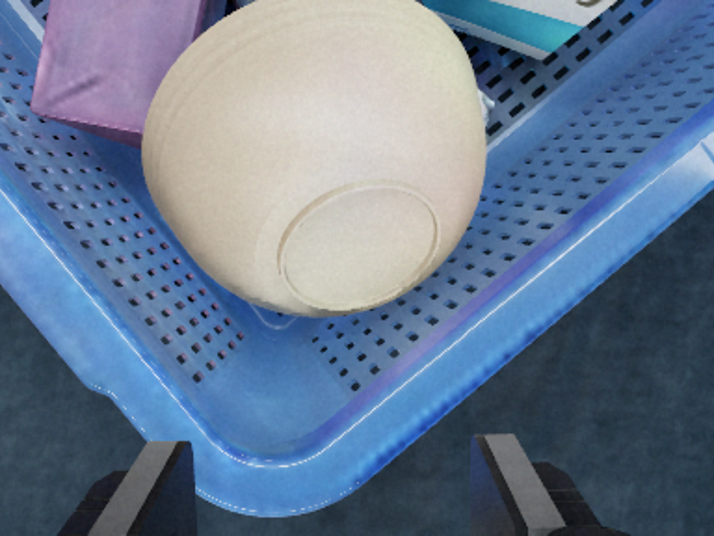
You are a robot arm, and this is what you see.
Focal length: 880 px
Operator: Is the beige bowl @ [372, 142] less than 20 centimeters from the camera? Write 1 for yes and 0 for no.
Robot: 0
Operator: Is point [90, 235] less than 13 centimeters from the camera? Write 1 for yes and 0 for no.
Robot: 0
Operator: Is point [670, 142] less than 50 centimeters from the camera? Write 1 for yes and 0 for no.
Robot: 1
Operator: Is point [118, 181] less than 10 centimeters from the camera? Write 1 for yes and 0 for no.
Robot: 0
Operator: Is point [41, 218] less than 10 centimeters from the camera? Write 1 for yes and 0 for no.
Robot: 0
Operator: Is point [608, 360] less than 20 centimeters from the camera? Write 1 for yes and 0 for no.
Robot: 0
